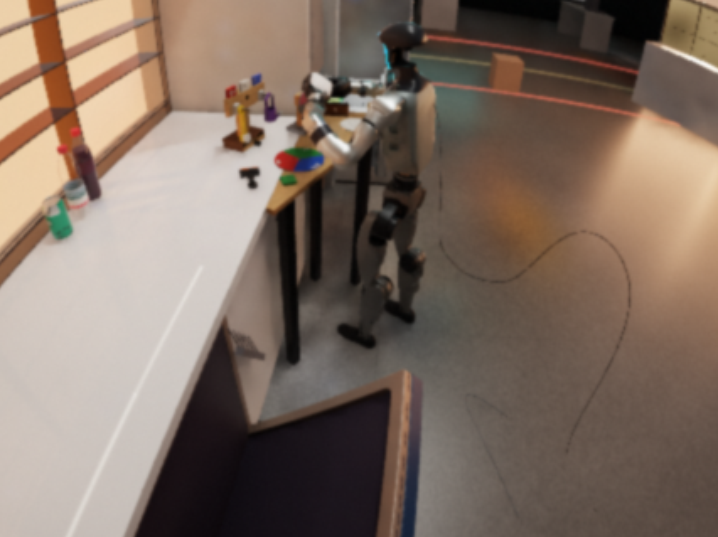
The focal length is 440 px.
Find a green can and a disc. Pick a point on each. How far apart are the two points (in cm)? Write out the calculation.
Green can: pixel (56, 204), depth ≈ 103.7 cm
Disc: pixel (295, 155), depth ≈ 145.4 cm
Difference across the image ≈ 64.7 cm
Depth difference = 145.4 − 103.7 = 41.7 cm
Total distance = √(difference across the image² + depth difference²) = √(64.7² + 41.7²) = 77.0 cm
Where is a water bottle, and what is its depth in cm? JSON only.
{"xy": [66, 170], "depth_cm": 107.3}
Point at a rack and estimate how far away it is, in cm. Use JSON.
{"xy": [253, 98], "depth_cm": 147.0}
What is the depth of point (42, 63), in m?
1.110
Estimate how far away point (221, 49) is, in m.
1.623
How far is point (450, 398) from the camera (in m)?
1.596
